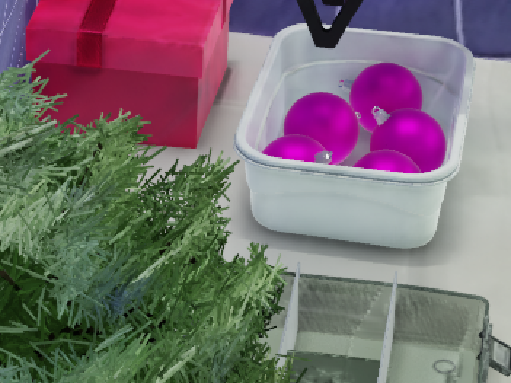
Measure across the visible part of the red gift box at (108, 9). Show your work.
Physical size ≈ 15.1 cm
Opposite edges: (37, 3), (225, 21)
Size in pixels = √((225 - 37)² + (21 - 3)²) = 189 px
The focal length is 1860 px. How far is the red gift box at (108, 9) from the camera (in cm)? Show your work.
Distance from the camera = focal length × physical size / size in pixels = 1860 × 15.1 / 189 = 148.6 cm
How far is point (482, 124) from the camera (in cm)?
152.3
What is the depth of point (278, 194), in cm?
134.6
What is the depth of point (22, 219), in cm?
66.2
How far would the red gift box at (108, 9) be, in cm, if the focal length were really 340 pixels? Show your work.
Distance from the camera = focal length × physical size / size in pixels = 340 × 15.1 / 189 = 27.2 cm
